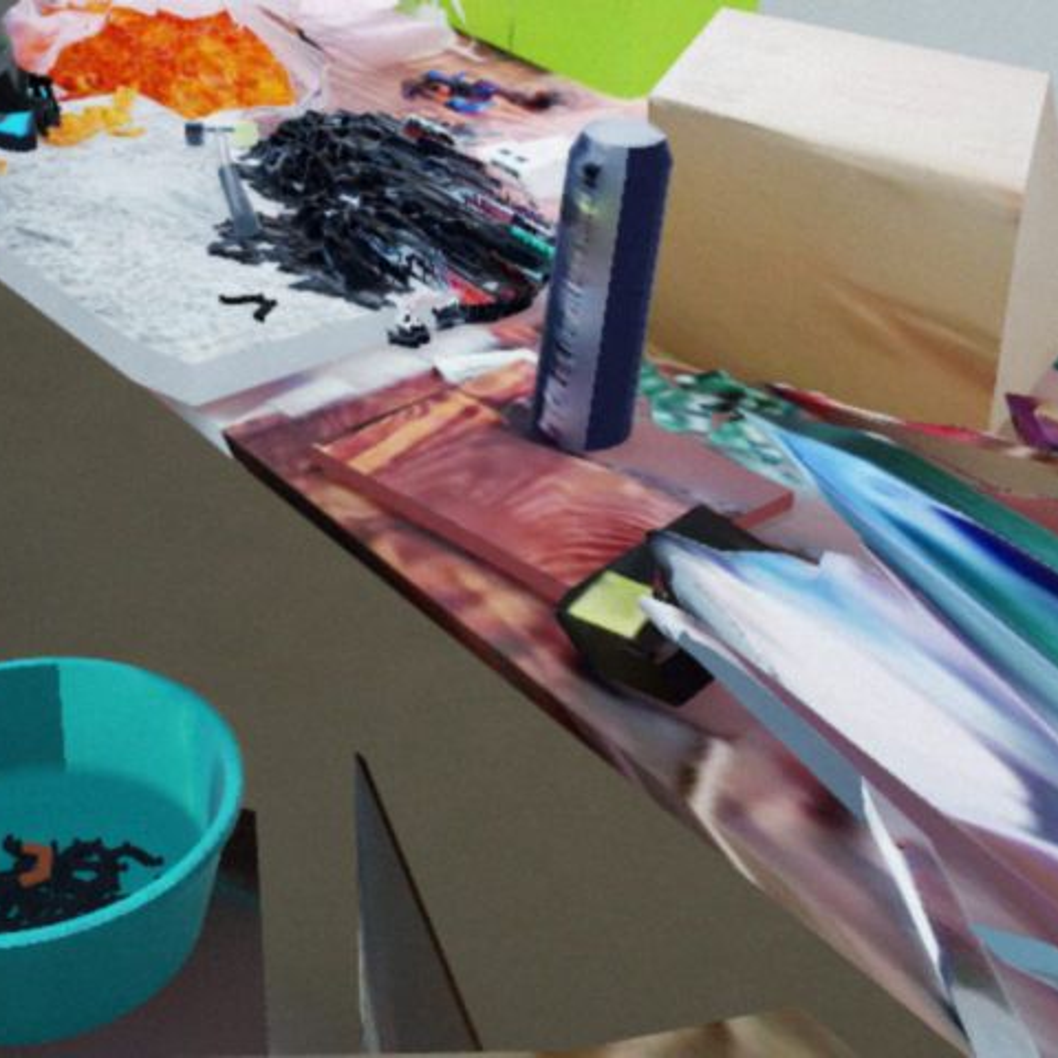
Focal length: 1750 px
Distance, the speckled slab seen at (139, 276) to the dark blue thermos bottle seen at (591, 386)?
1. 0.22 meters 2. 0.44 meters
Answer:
2. 0.44 meters
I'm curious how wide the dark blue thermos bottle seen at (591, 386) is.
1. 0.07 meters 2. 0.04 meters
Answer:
1. 0.07 meters
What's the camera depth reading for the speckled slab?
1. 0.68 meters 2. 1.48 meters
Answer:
2. 1.48 meters
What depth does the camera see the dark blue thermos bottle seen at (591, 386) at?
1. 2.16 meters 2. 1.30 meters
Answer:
2. 1.30 meters
